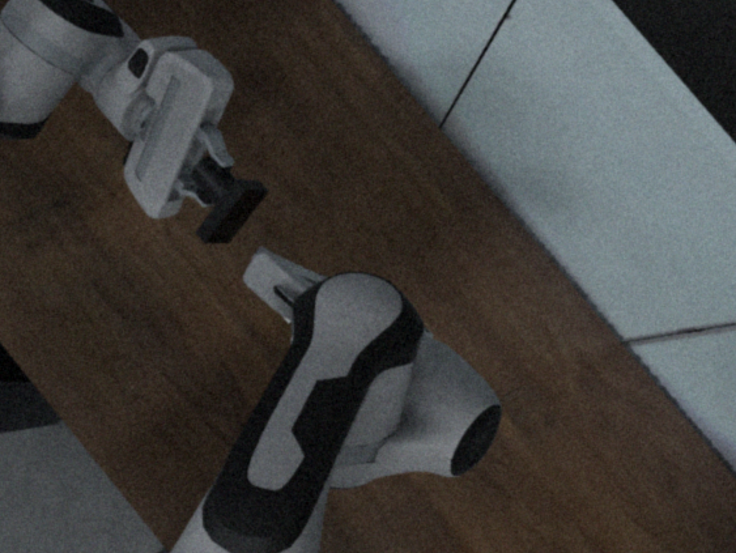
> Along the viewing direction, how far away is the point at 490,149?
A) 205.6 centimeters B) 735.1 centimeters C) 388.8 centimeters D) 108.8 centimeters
D
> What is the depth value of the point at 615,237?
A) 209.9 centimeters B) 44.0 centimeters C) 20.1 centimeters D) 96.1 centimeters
D
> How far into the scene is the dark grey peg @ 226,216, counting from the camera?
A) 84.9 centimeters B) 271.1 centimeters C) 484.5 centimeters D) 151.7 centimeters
A
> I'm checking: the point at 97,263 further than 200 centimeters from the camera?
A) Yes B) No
B
